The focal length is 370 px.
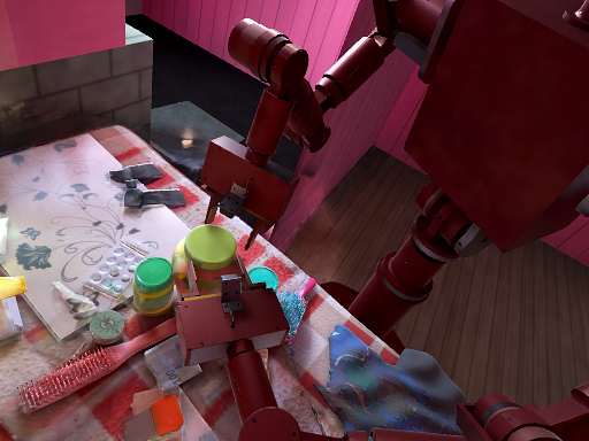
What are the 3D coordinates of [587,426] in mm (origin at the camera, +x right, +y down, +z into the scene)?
(323, 228, 403)

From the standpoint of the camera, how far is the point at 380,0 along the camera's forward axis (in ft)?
2.40

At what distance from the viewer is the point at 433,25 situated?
0.66 m

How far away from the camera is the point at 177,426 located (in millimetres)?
515

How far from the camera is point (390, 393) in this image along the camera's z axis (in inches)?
24.70

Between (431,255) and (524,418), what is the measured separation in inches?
15.98

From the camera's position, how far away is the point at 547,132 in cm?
49.1

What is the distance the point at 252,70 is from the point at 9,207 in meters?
0.54

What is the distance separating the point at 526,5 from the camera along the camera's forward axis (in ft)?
1.66

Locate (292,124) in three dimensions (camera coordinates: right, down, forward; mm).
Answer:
(-3, -167, 637)

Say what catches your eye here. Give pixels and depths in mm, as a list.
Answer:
- floral board (69,227): 689 mm
- beige banknote (144,399): 532 mm
- pink hairbrush (82,376): 521 mm

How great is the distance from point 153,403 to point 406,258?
0.59 meters

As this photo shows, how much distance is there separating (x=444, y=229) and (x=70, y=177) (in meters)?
0.79

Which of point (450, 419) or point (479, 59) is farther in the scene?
point (450, 419)

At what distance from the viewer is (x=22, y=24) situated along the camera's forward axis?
0.74 m

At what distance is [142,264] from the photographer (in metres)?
0.59

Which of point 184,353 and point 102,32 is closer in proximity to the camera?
point 184,353

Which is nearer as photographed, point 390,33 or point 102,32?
point 390,33
